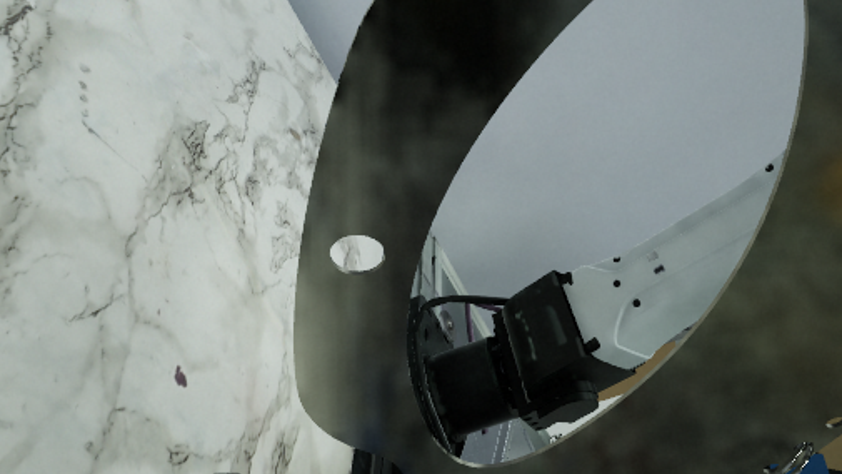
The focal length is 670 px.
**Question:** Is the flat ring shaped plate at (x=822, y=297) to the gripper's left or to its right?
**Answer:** right

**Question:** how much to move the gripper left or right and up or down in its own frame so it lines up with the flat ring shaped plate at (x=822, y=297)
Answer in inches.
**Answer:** right 2.9 inches, up 0.9 inches

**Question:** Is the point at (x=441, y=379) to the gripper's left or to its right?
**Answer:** right

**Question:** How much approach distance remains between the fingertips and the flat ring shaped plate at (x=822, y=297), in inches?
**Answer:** about 0.6 inches

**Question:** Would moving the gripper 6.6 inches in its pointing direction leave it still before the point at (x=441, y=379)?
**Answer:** yes

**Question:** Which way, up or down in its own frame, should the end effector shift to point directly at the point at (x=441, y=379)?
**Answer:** down

